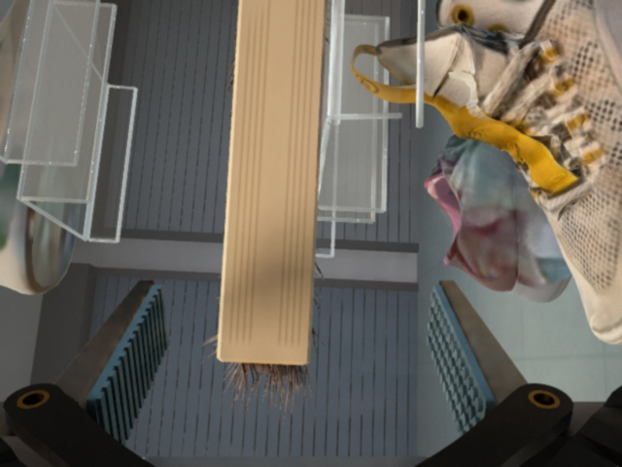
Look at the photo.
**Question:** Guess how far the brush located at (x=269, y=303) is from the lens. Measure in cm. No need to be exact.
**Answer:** 21 cm

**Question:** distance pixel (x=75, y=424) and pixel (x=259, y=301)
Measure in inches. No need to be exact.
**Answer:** 4 in

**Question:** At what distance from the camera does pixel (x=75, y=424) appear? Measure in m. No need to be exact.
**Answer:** 0.11 m

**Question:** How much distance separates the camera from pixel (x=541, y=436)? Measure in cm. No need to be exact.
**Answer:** 11 cm

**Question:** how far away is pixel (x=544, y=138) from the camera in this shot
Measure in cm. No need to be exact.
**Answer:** 27 cm

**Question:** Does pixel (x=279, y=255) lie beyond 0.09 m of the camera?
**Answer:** yes

